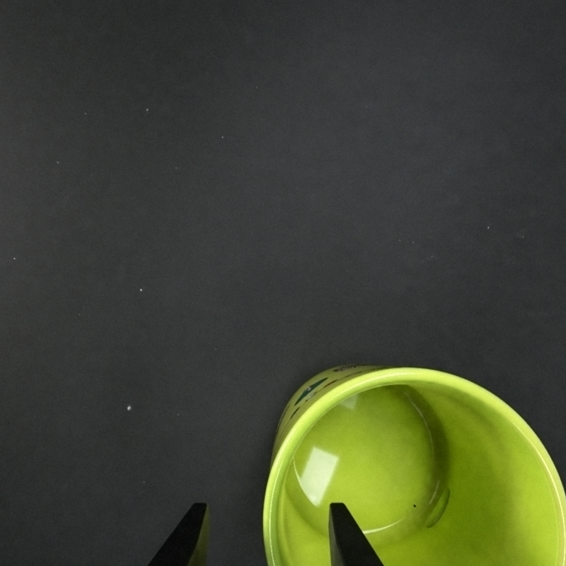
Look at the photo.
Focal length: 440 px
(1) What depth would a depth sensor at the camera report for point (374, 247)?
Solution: approximately 23.2cm
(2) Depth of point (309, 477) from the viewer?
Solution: approximately 20.5cm
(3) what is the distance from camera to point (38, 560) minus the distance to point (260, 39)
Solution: approximately -4.2cm
